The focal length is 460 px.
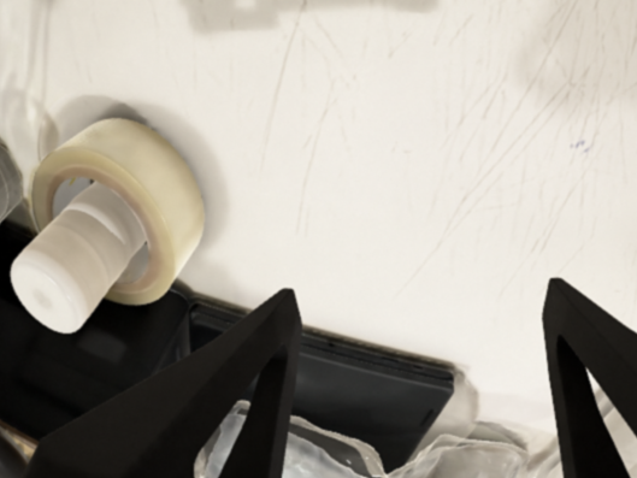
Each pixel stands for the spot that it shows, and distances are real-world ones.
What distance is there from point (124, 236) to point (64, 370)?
0.101 m

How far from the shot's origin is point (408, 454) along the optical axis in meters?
0.384

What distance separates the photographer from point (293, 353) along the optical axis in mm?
116

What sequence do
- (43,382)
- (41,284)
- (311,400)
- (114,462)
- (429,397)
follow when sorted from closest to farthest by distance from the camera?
(114,462), (41,284), (43,382), (429,397), (311,400)

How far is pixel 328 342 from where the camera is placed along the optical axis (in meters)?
0.332

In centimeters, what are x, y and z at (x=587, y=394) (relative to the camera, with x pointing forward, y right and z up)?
(8.6, 5.9, -3.6)

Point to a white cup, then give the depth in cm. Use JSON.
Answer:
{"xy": [100, 241], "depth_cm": 24.0}

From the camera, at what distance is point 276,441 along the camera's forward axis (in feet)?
0.333

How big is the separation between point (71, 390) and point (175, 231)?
0.126m

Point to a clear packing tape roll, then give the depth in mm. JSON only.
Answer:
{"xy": [164, 255], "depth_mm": 260}

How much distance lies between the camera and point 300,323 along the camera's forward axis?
0.407ft

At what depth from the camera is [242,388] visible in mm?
86

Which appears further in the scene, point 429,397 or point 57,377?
point 429,397

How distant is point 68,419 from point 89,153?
157 millimetres

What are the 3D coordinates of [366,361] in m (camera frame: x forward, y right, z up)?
(0.325, 0.033, -0.090)

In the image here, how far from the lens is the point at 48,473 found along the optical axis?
0.165ft

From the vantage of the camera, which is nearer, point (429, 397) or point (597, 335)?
point (597, 335)

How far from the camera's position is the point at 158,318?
317mm

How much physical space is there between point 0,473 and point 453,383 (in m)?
0.326
